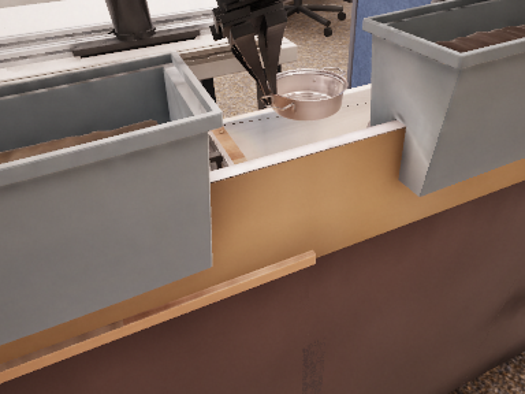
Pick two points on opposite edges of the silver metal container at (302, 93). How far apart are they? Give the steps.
Physical size ≈ 8.2 cm
Opposite edges: (270, 93), (343, 93)
Size in the image = 343 − 270 = 73 px
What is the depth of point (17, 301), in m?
0.201
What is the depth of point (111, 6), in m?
0.596
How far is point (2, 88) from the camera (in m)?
0.213
